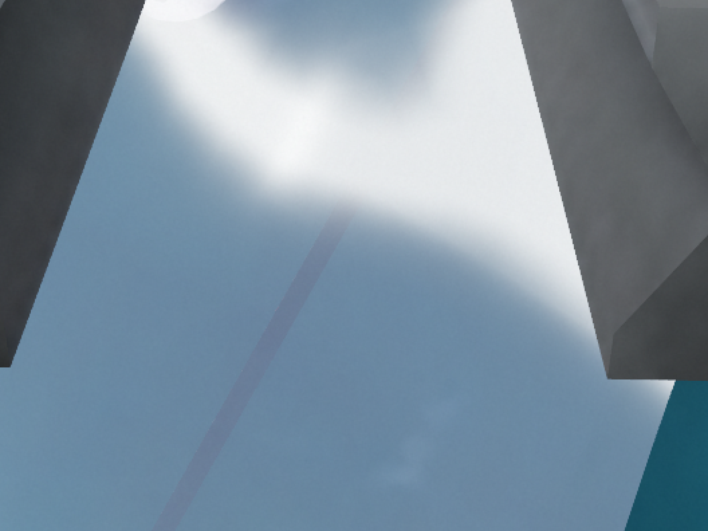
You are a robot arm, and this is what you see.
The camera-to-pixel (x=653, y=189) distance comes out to seven centimetres.
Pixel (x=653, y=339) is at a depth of six centimetres.
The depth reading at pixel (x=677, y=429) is twenty centimetres.
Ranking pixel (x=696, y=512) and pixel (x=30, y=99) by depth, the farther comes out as pixel (x=696, y=512).
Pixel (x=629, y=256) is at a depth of seven centimetres.
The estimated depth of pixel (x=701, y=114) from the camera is six centimetres.
